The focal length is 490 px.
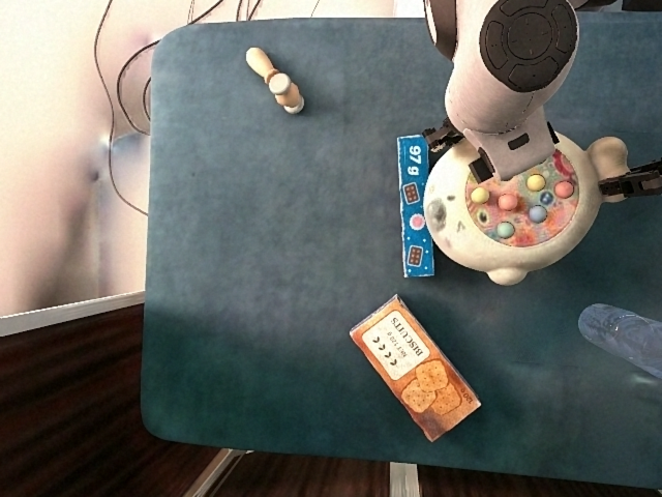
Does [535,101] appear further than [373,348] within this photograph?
No

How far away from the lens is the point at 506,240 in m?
0.642

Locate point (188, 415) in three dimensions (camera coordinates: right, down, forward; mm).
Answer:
(-246, 289, 843)

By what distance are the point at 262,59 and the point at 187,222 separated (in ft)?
0.973

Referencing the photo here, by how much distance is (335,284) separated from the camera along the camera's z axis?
0.806 meters

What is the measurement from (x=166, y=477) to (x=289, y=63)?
2.740 ft

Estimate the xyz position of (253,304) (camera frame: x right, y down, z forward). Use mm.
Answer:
(-130, 95, 825)

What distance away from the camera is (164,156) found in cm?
84.2

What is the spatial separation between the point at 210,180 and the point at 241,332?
0.264 meters

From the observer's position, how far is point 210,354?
0.837 metres

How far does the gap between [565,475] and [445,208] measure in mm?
470

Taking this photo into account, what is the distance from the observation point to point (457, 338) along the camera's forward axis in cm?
78.0

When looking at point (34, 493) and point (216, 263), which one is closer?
point (34, 493)

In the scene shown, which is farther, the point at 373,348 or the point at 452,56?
the point at 373,348

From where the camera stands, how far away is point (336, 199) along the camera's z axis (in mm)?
803

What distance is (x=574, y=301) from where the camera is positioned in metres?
0.755

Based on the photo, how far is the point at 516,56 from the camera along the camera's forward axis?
0.361 m

